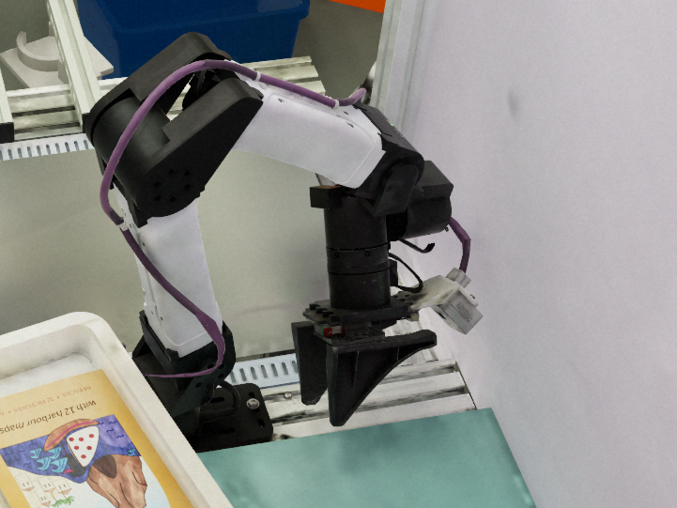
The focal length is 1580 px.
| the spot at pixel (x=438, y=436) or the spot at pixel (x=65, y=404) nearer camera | The spot at pixel (x=65, y=404) |
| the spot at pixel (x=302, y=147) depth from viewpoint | 1.3 m |
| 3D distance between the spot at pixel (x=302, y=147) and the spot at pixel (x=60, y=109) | 0.6 m |
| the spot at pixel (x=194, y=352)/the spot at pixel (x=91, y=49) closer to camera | The spot at pixel (x=194, y=352) |
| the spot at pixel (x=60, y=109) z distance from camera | 1.9 m |
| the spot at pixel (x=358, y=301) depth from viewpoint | 1.4 m |
